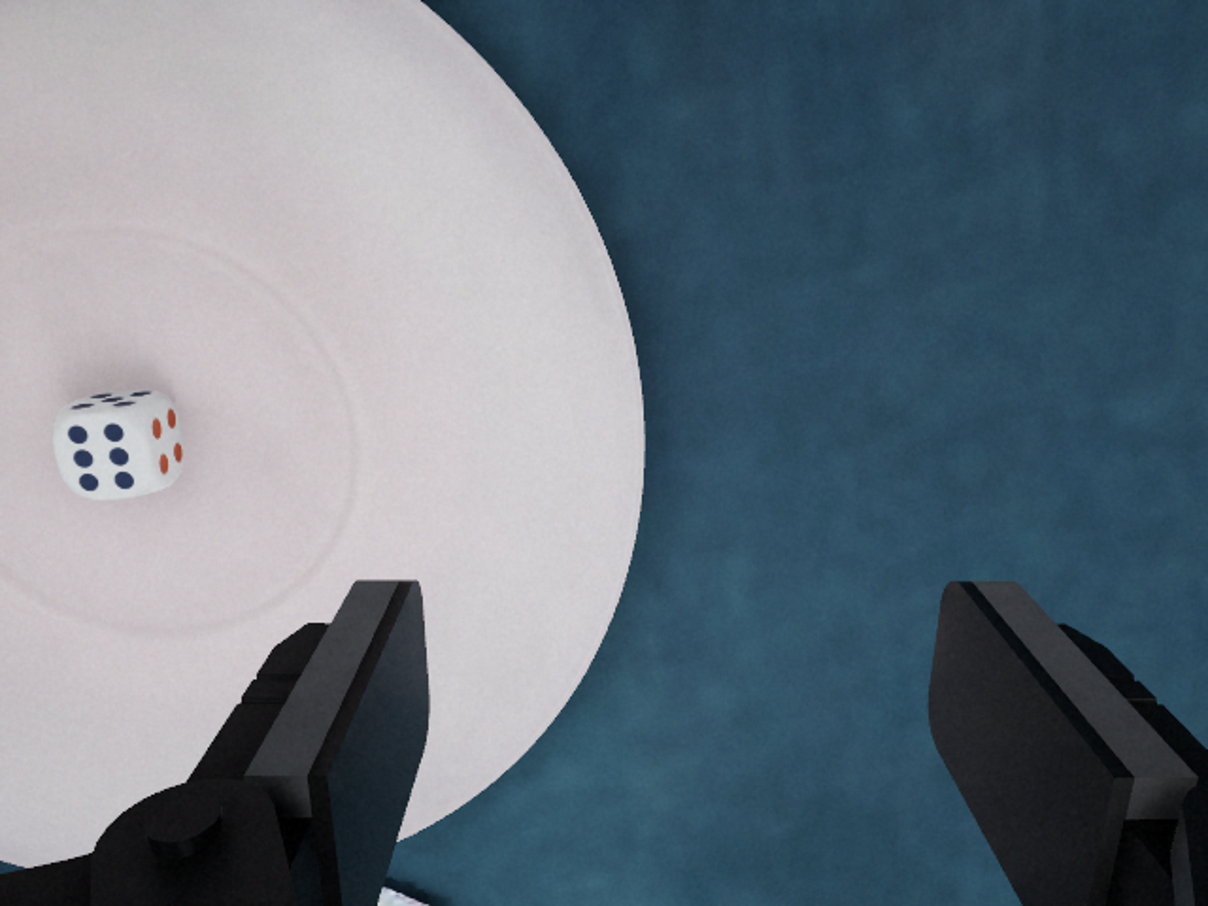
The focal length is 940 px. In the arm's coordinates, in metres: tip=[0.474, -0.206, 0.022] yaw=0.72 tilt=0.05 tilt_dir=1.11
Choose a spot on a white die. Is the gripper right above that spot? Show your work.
White die: at (97, 429)
Where the gripper would land: (631, 452)
Offset right in the picture ~ -0.099 m
Offset up in the picture ~ 0.007 m
Picture right, in the arm's axes = (cos(yaw), sin(yaw)) = (cos(0.72), sin(0.72)) = (0.752, 0.659)
Picture up, in the arm's axes = (-sin(yaw), cos(yaw)) = (-0.659, 0.752)
Move = offset right * picture right + offset up * picture up = -0.099 * (0.752, 0.659) + 0.007 * (-0.659, 0.752) = (-0.079, -0.060) m
New position = tip + move = (0.474, -0.206) + (-0.079, -0.060) = (0.395, -0.266) m
Length of the move = sqrt((-0.079)**2 + (-0.060)**2) = 0.099 m
Lined up (within 0.02 m)? 0.099 >= 0.02, so no
